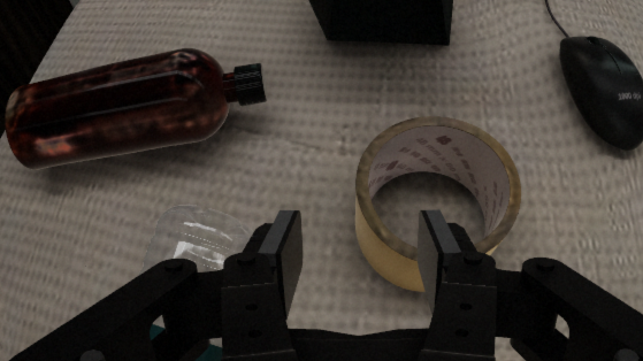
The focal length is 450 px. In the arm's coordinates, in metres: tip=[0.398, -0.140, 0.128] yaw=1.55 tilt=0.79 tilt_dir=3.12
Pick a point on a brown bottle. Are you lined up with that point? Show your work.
Brown bottle: at (150, 104)
Spot straight below the gripper: (360, 311)
Offset right in the picture ~ -0.131 m
Offset up in the picture ~ 0.108 m
Picture right, in the arm's axes = (cos(yaw), sin(yaw)) = (cos(1.55), sin(1.55)) = (0.021, 1.000)
Picture up, in the arm's axes = (-sin(yaw), cos(yaw)) = (-1.000, 0.021)
Move = offset right * picture right + offset up * picture up = -0.131 * (0.021, 1.000) + 0.108 * (-1.000, 0.021) = (-0.111, -0.129) m
Target = tip + move = (0.398, -0.140) + (-0.111, -0.129) = (0.287, -0.269) m
Distance to move = sqrt((-0.111)**2 + (-0.129)**2) = 0.170 m
Lined up (within 0.02 m)? 0.170 >= 0.02, so no
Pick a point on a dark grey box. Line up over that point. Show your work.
Dark grey box: at (410, 1)
Spot straight below the gripper: (360, 311)
Offset right in the picture ~ 0.044 m
Offset up in the picture ~ 0.267 m
Picture right, in the arm's axes = (cos(yaw), sin(yaw)) = (cos(1.55), sin(1.55)) = (0.021, 1.000)
Picture up, in the arm's axes = (-sin(yaw), cos(yaw)) = (-1.000, 0.021)
Move = offset right * picture right + offset up * picture up = 0.044 * (0.021, 1.000) + 0.267 * (-1.000, 0.021) = (-0.266, 0.050) m
Target = tip + move = (0.398, -0.140) + (-0.266, 0.050) = (0.132, -0.090) m
Distance to move = sqrt((-0.266)**2 + 0.050**2) = 0.271 m
Already lined up (within 0.02 m)? 0.271 >= 0.02, so no
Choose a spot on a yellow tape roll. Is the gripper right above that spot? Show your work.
Yellow tape roll: at (444, 151)
Spot straight below the gripper: (360, 311)
Offset right in the picture ~ 0.052 m
Offset up in the picture ~ 0.092 m
Picture right, in the arm's axes = (cos(yaw), sin(yaw)) = (cos(1.55), sin(1.55)) = (0.021, 1.000)
Picture up, in the arm's axes = (-sin(yaw), cos(yaw)) = (-1.000, 0.021)
Move = offset right * picture right + offset up * picture up = 0.052 * (0.021, 1.000) + 0.092 * (-1.000, 0.021) = (-0.091, 0.054) m
Target = tip + move = (0.398, -0.140) + (-0.091, 0.054) = (0.307, -0.086) m
Distance to move = sqrt((-0.091)**2 + 0.054**2) = 0.106 m
Lined up (within 0.02 m)? 0.106 >= 0.02, so no
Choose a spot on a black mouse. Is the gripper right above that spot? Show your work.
Black mouse: at (605, 108)
Spot straight below the gripper: (360, 311)
Offset right in the picture ~ 0.178 m
Offset up in the picture ~ 0.127 m
Picture right, in the arm's axes = (cos(yaw), sin(yaw)) = (cos(1.55), sin(1.55)) = (0.021, 1.000)
Picture up, in the arm's axes = (-sin(yaw), cos(yaw)) = (-1.000, 0.021)
Move = offset right * picture right + offset up * picture up = 0.178 * (0.021, 1.000) + 0.127 * (-1.000, 0.021) = (-0.123, 0.181) m
Target = tip + move = (0.398, -0.140) + (-0.123, 0.181) = (0.275, 0.041) m
Distance to move = sqrt((-0.123)**2 + 0.181**2) = 0.219 m
Lined up (within 0.02 m)? 0.219 >= 0.02, so no
